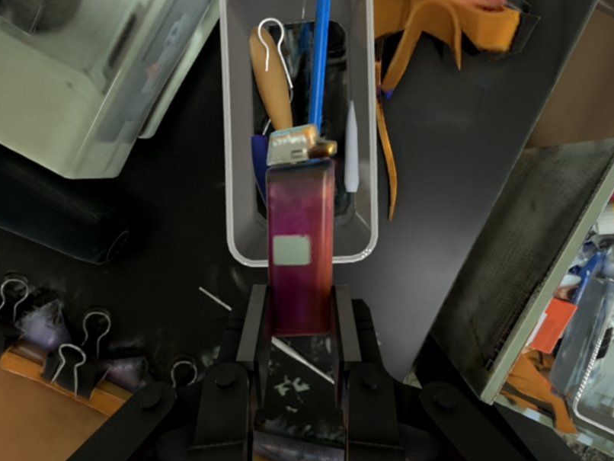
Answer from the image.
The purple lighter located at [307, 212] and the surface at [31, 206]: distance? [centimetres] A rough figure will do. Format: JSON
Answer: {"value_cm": 18}
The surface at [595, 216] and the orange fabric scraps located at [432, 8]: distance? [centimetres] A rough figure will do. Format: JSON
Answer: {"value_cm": 28}
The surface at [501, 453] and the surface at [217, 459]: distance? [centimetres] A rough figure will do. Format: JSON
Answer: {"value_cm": 6}
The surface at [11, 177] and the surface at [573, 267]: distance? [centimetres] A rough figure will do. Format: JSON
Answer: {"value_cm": 55}
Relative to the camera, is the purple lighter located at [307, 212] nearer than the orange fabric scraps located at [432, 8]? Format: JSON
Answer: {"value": true}
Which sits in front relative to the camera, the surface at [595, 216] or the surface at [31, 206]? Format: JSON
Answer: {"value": "surface at [31, 206]"}
